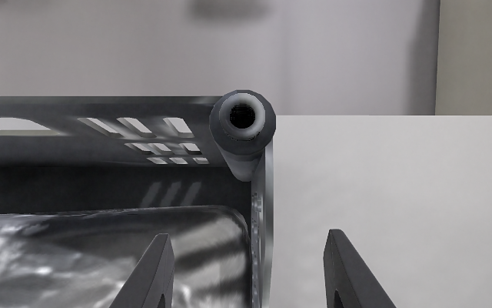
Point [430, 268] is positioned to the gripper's right.
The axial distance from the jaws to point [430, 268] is 87 millimeters.
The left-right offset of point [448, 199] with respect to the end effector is 150 millimeters right.
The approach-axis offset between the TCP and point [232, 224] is 41 millimeters.
